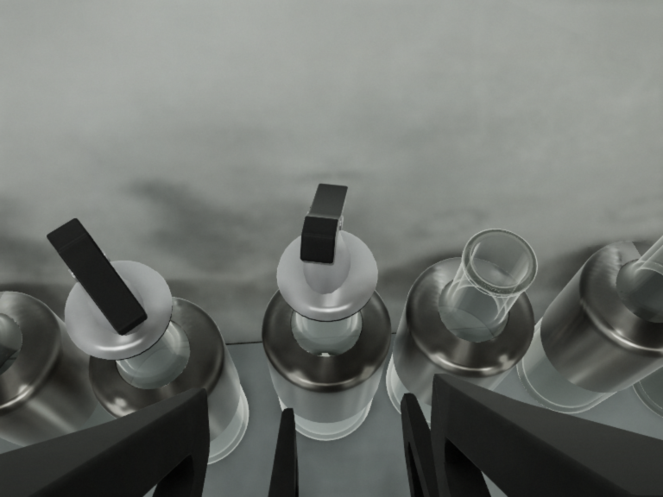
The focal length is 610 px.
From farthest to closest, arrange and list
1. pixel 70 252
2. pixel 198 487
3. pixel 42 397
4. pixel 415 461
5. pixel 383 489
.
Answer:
pixel 383 489, pixel 42 397, pixel 415 461, pixel 70 252, pixel 198 487

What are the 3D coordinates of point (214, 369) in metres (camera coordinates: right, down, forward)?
(-0.046, 0.047, 0.239)

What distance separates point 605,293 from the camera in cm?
25.4

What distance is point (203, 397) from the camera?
119 millimetres

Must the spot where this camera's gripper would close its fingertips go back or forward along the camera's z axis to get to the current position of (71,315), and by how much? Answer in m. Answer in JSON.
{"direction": "forward", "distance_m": 0.068}

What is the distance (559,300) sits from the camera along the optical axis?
0.287 metres

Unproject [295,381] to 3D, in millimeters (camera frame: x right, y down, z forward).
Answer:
(-14, 52, 239)

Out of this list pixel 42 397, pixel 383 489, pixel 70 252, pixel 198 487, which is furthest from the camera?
pixel 383 489

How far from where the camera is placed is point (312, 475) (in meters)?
0.324

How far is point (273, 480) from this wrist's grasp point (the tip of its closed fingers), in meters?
0.070

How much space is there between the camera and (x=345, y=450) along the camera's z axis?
0.330 m

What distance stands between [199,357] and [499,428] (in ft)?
0.579

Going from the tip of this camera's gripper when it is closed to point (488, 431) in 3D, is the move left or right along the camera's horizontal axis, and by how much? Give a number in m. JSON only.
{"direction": "right", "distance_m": 0.024}

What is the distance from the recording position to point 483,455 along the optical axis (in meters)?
0.086

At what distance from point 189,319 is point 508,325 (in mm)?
128

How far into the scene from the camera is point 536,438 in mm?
67

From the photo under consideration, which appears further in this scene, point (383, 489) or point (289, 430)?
point (383, 489)

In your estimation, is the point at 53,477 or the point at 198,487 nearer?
the point at 53,477

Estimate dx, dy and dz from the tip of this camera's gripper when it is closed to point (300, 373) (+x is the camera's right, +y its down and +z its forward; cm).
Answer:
(-1.0, 1.6, 11.3)

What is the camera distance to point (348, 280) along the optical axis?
0.198 m

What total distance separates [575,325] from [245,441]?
0.592 feet

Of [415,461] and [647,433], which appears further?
[647,433]

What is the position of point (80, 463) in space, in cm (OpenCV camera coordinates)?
(-2.8, 2.4, 6.8)

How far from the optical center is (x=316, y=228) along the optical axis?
0.167 meters

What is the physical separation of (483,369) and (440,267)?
46 mm

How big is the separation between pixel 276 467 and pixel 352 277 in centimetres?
6.3
